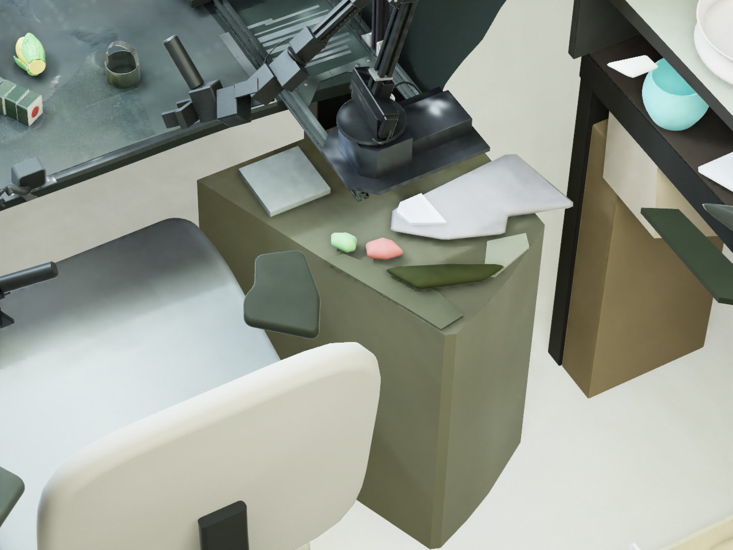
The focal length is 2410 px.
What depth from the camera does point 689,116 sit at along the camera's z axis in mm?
3671

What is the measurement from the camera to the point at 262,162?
3905 mm

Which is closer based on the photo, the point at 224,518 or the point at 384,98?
the point at 224,518

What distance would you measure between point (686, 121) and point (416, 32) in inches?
17.25

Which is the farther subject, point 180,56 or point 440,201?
point 440,201

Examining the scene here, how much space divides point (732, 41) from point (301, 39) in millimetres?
642

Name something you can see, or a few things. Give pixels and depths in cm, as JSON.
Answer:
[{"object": "toy corn", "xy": [35, 49], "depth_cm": 374.4}, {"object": "biscuit cutter", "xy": [130, 81], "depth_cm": 374.6}, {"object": "light grey box", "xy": [286, 183], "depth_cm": 387.4}, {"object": "green sushi roll", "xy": [33, 105], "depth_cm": 367.6}]

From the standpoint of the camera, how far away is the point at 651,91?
12.049 ft

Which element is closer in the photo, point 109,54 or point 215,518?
point 215,518

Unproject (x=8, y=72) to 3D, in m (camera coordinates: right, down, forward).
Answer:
(-0.559, -0.317, 3.772)

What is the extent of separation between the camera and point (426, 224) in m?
3.809

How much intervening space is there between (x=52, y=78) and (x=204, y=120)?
391 mm

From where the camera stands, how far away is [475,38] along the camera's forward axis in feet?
12.037

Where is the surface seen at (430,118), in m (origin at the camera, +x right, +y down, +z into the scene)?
(0.097, -0.236, 3.641)

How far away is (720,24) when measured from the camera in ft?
11.668

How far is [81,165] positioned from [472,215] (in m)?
0.628

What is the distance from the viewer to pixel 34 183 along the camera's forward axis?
359.0 cm

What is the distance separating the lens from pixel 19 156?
143.73 inches
